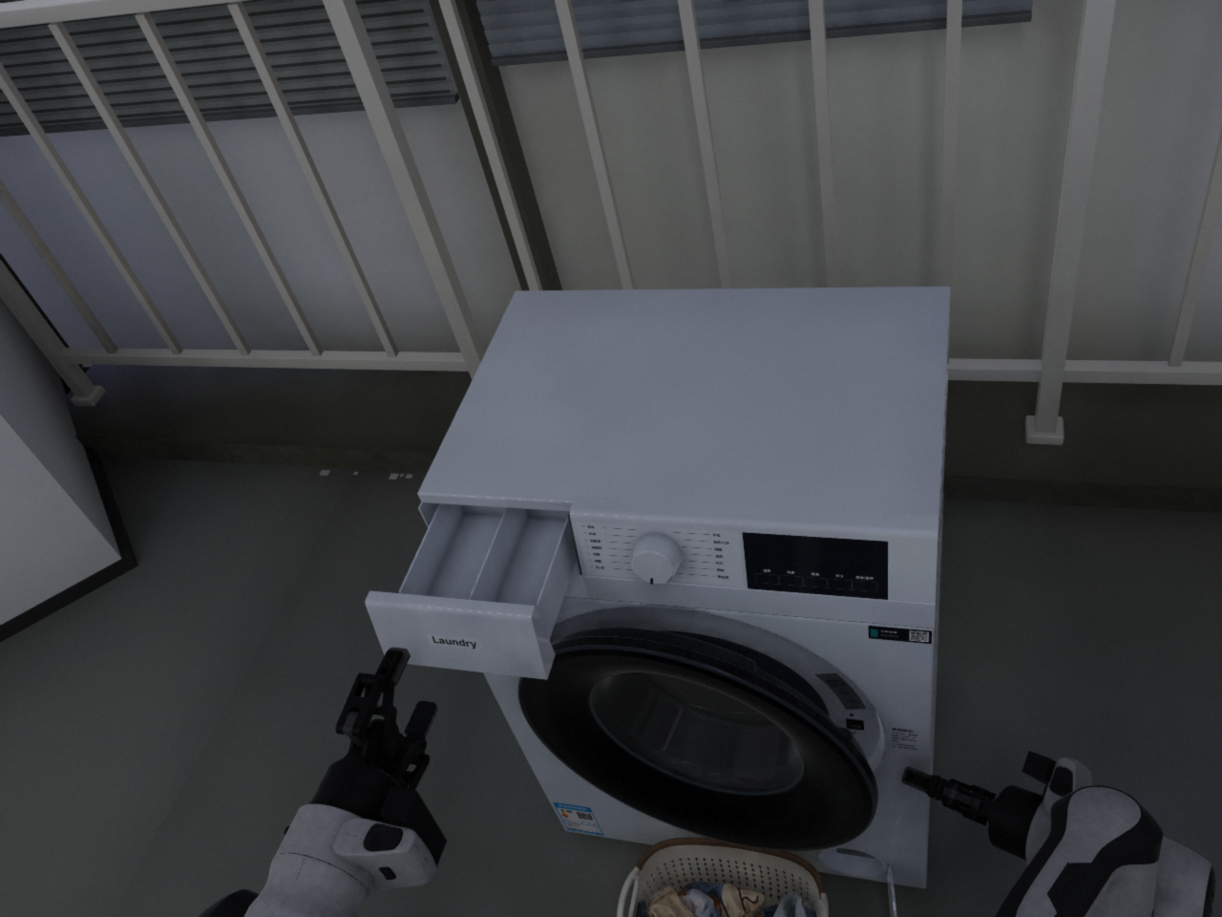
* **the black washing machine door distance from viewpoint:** 1.3 meters
